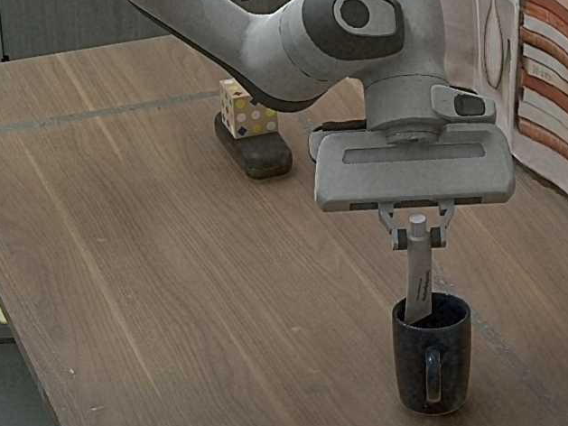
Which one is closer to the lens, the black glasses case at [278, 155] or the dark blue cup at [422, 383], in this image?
the dark blue cup
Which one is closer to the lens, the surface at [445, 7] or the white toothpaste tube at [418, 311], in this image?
the white toothpaste tube at [418, 311]
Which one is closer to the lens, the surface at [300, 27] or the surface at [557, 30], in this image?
the surface at [300, 27]
